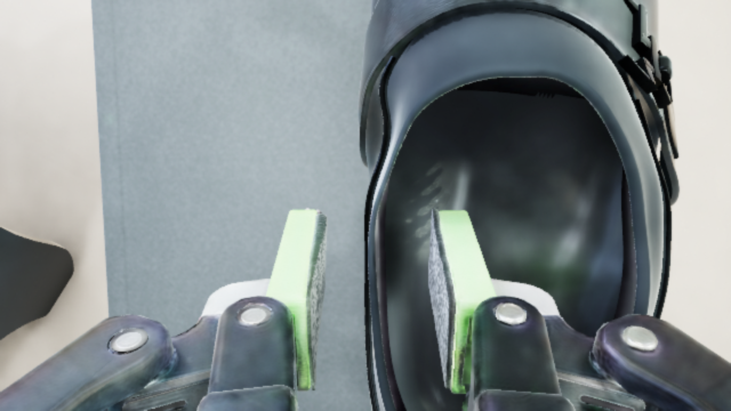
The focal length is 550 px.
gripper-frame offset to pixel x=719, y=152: right 175mm, down 30mm and forward 144mm
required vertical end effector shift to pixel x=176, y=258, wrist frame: down 51mm
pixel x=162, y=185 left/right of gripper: left
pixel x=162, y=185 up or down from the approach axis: down
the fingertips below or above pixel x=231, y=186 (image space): below
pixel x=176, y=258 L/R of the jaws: left
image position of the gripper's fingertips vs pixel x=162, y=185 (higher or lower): lower
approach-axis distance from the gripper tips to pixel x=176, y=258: 76mm
